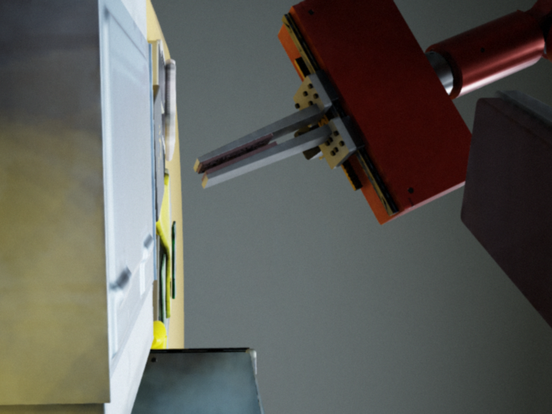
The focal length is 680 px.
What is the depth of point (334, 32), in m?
0.475
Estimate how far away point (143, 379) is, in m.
0.336
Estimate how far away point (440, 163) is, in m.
0.461
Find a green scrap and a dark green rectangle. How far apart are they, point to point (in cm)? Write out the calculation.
Green scrap: pixel (163, 281), depth ≈ 81.6 cm
Dark green rectangle: pixel (173, 247), depth ≈ 87.3 cm
Offset in the image plane ≈ 3.8 cm
Depth offset = 87.3 - 81.6 = 5.7 cm
Total distance = sqrt(offset in the image plane^2 + depth offset^2) = sqrt(3.8^2 + 5.7^2) = 6.9 cm
